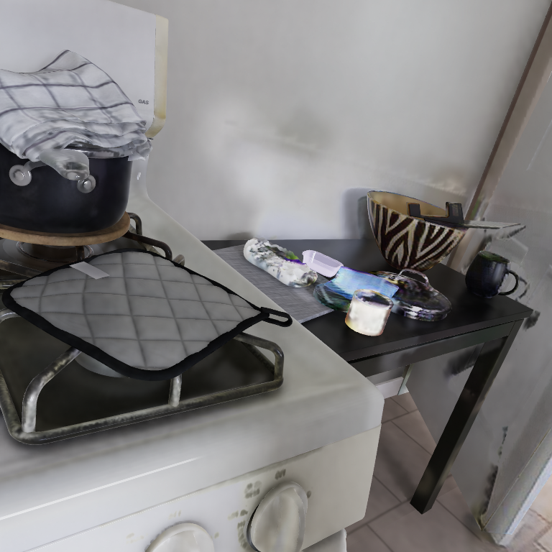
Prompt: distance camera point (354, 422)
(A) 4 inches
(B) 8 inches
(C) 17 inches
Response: C

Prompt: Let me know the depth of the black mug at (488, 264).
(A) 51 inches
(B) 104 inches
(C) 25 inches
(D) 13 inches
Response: A

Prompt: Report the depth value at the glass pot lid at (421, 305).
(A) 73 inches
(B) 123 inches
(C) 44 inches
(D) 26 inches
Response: C

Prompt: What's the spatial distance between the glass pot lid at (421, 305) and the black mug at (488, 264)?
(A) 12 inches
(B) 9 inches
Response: A

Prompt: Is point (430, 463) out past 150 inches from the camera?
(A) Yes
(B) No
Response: B

